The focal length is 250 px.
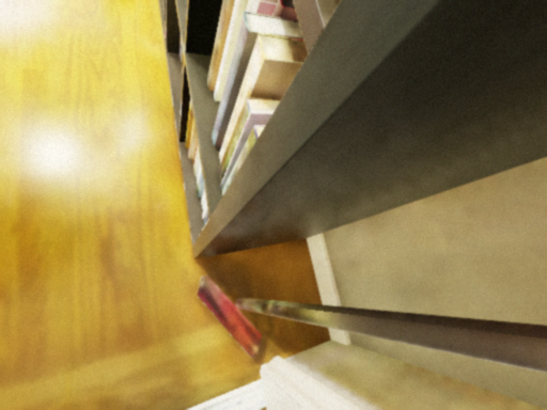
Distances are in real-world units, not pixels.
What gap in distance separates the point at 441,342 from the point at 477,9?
26.2 cm

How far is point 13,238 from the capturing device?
0.622 metres

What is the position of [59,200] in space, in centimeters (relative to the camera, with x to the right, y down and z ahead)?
(-57.9, -1.3, 67.9)

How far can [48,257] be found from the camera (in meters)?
0.636

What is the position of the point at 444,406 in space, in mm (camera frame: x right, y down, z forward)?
(289, 340, 423)

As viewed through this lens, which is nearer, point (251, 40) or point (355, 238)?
point (251, 40)

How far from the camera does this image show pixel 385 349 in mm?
649

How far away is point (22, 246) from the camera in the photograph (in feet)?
2.049

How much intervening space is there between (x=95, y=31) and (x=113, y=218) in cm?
65.8

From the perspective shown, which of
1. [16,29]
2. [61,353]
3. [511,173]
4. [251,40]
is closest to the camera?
[251,40]

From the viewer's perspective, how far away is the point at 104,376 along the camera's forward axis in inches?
24.07

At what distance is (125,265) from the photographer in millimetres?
692

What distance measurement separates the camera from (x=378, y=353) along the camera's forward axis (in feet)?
2.192

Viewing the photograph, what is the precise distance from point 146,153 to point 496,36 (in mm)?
866

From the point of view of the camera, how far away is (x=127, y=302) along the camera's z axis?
67.0cm

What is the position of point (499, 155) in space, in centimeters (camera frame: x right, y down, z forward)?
(23.5, -5.2, 26.1)

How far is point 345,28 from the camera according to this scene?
0.327ft

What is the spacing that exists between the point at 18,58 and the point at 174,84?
0.431m

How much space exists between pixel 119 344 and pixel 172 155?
0.555m

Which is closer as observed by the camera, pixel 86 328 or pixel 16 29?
pixel 86 328

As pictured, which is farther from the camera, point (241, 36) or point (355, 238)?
point (355, 238)

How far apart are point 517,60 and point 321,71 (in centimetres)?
7.8

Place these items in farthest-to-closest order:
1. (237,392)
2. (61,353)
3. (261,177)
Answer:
(237,392) → (61,353) → (261,177)
